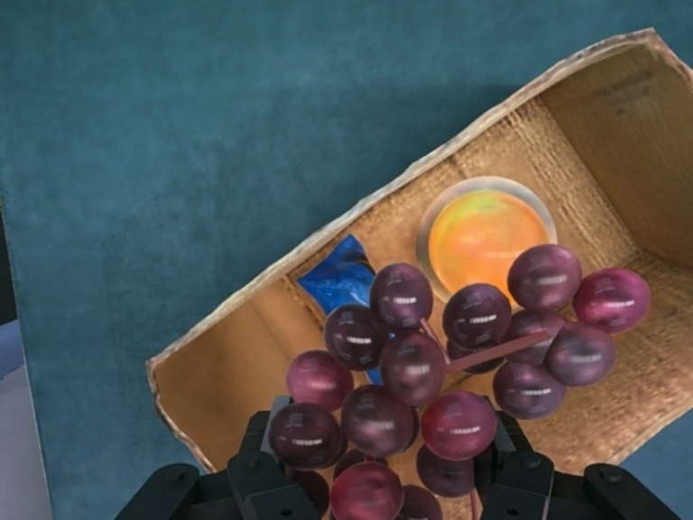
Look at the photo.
Q1. Quick one: depth of the dark red grapes located at (568,353)? Reply in plain English.
A1. It's roughly 165 mm from the lens.

Q2. From this vantage point, how far off is pixel (231,378)? Reply in plain English.
A2. Roughly 312 mm from the viewpoint.

Q3. Find the distance between pixel (546,175) and the camera. Reply in plain English.
A3. It's about 374 mm away.

Q4. Report the point-to-point distance between the dark red grapes located at (568,353) and pixel (281,459). Reply in plain English.
A4. Estimated: 82 mm.

Q5. Range to pixel (211,304)? Reply in plain English.
A5. About 408 mm.

